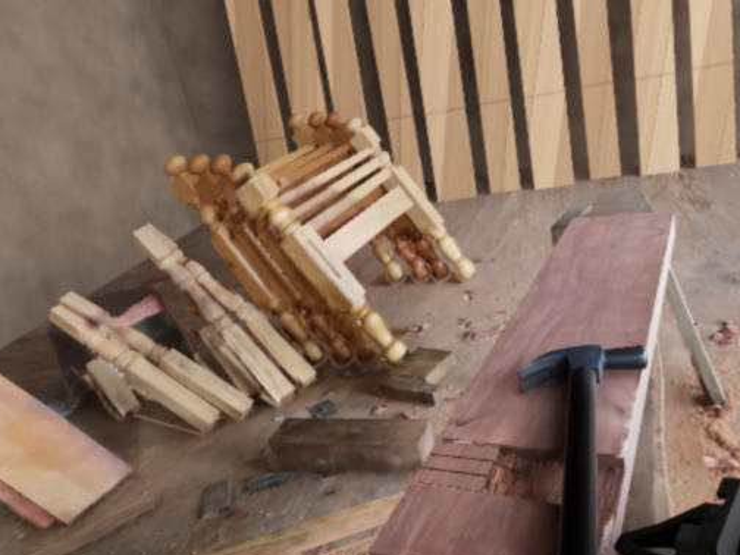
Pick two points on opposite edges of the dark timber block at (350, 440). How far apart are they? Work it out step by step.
Physical span ≈ 12.1 cm
Edges: (350, 418), (350, 475)
Apparent span = 475 - 418 = 57 px
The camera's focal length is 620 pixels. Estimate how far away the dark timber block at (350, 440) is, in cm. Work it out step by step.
Distance = focal length · physical span / apparent span = 620 · 12.1 / 57 = 131.6 cm
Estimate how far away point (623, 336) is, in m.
0.716
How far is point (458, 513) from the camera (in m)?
0.511
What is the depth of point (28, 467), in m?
1.437
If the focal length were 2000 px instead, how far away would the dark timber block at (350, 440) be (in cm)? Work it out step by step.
Distance = focal length · physical span / apparent span = 2000 · 12.1 / 57 = 424.6 cm
